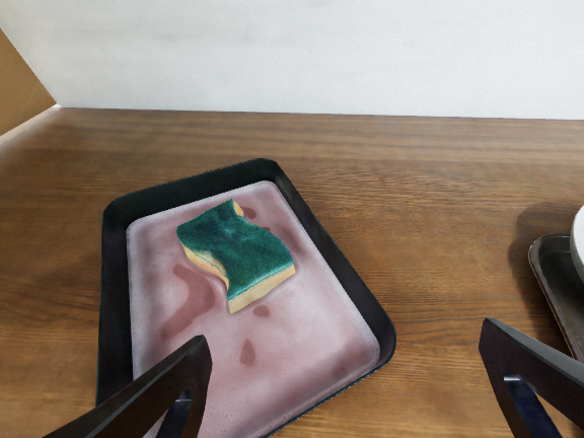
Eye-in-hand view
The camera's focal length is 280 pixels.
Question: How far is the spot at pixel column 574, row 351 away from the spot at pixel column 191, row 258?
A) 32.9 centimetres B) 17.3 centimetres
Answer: A)

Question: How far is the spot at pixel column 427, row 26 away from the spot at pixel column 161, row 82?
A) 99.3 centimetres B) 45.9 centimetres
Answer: B)

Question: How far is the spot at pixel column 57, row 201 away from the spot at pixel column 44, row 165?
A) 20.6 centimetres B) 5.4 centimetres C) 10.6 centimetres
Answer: C)

